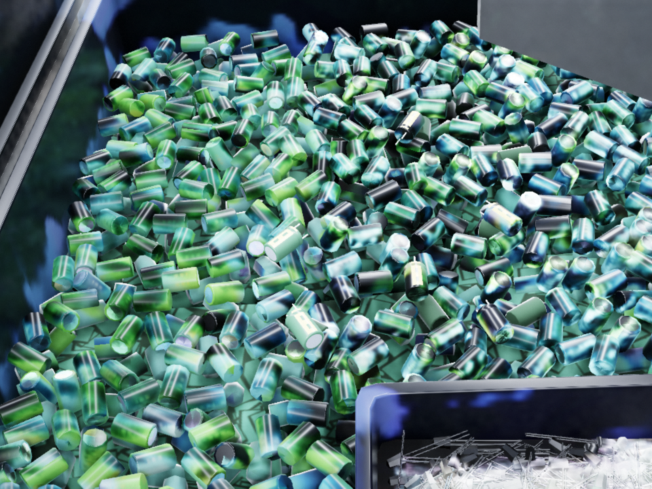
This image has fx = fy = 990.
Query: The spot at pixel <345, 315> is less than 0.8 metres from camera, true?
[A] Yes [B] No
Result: A
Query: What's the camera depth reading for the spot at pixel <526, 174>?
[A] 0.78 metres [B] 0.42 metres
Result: B
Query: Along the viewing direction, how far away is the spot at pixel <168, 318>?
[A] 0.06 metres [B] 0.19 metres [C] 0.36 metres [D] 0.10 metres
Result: C
